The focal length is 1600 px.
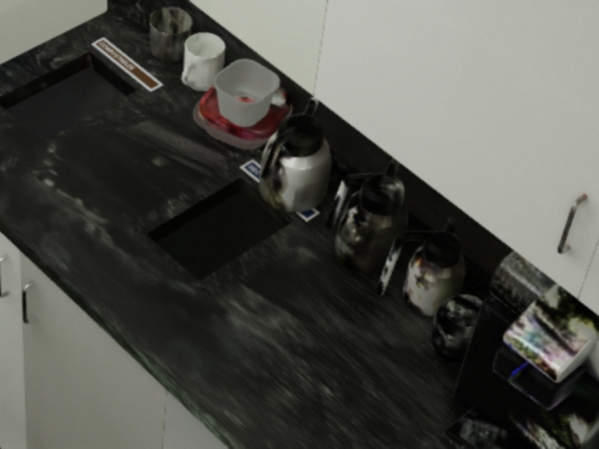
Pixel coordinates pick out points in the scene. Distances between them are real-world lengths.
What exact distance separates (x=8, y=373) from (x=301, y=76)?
3.507 feet

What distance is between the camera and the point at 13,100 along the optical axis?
3.137 metres

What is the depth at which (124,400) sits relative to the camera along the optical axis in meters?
2.872

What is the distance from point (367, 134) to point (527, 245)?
319mm

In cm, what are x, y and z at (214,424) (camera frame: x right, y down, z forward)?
(-14.1, 32.9, 263.7)

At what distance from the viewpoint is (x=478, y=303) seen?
8.990 feet

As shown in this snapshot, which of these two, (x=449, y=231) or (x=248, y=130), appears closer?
(x=449, y=231)

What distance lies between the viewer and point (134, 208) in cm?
293.6

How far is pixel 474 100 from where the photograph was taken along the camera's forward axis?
2.235 m

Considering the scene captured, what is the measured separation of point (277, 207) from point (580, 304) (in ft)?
2.370

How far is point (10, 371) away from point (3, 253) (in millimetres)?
344

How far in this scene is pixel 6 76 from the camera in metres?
3.144

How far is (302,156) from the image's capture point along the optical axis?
9.479ft

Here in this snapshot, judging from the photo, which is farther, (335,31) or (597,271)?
(335,31)

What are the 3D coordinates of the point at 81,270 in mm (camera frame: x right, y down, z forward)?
(-383, 80, 2822)

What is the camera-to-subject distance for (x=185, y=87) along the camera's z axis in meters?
3.176

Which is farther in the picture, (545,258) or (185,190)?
(185,190)
